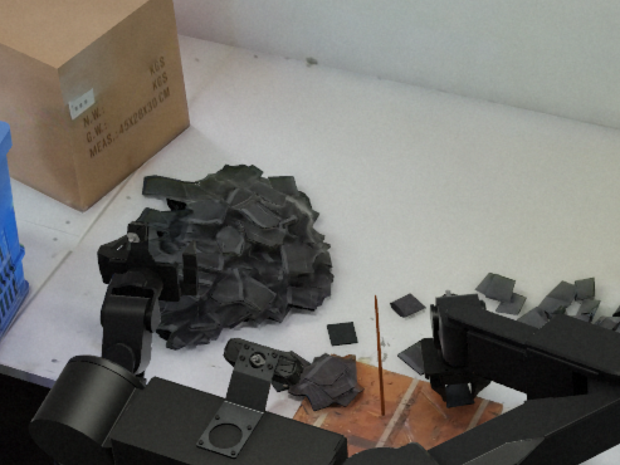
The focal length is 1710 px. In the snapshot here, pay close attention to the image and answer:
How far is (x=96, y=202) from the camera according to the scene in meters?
2.891

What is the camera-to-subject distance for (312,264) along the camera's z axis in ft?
8.773

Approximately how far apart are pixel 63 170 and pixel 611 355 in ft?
3.594

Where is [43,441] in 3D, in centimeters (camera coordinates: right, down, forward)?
(-33.0, 26.0, 212.7)

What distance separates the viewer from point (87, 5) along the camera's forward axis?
2800 millimetres

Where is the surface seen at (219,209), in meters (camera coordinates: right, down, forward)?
(-0.143, -0.037, 2.712)

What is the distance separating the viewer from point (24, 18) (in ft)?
9.127

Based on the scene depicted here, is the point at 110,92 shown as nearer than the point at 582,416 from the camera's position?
No

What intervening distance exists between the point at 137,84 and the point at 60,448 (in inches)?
35.62

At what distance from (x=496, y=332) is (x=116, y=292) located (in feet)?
1.848

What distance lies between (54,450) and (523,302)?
0.845m

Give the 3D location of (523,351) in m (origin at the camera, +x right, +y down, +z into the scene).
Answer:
(0.274, 0.153, 2.192)

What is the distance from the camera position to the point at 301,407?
2509mm

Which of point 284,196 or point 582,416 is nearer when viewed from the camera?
point 582,416

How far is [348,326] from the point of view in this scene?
8.655ft

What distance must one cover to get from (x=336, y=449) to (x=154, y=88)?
3.527 feet

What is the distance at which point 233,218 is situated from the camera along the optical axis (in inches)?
105.74

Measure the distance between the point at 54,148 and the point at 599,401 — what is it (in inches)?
44.37

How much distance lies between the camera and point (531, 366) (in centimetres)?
216.5

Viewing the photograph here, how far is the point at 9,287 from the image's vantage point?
266.8cm
